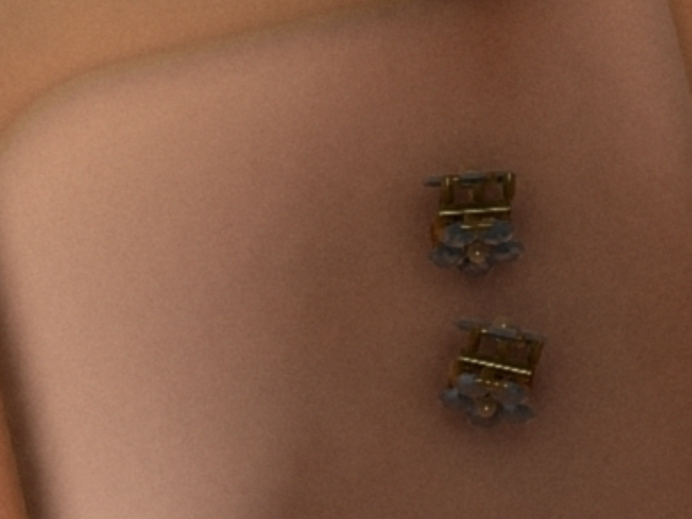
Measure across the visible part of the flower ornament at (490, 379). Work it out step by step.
Real size ≈ 1.9 cm
Edge pixels: (481, 427), (504, 316)
Size in pixels = √((504 − 481)² + (427 − 316)²) = 113 px
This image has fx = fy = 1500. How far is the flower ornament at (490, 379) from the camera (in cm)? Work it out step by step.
Distance = focal length × real size ÷ size in pixels = 1500 × 1.9 ÷ 113 = 25.2 cm
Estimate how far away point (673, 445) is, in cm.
25.1
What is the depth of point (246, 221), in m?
0.256
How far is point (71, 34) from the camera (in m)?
0.243
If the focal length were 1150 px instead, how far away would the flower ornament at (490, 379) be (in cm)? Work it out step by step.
Distance = focal length × real size ÷ size in pixels = 1150 × 1.9 ÷ 113 = 19.3 cm
